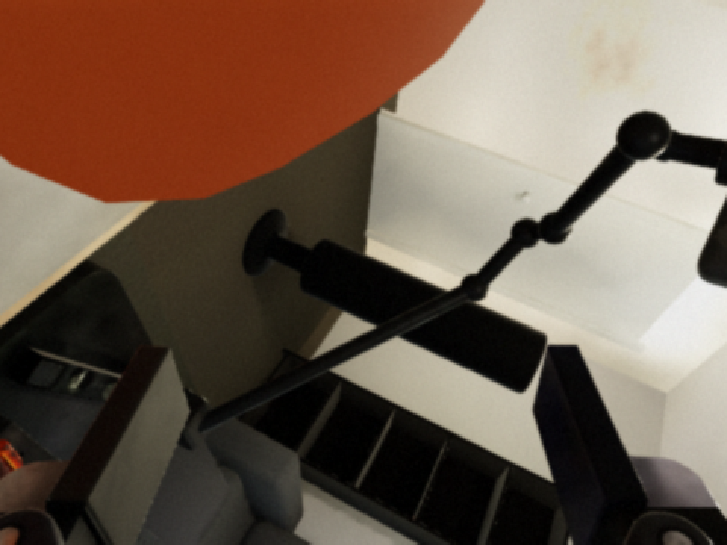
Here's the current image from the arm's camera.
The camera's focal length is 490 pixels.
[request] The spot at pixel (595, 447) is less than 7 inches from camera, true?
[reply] yes
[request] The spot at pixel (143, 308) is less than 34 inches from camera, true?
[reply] no
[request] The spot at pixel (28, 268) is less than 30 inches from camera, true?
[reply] yes
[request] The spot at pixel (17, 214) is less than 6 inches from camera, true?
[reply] no
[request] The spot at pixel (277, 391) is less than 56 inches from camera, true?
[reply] yes
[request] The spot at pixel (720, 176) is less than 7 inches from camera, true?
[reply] no
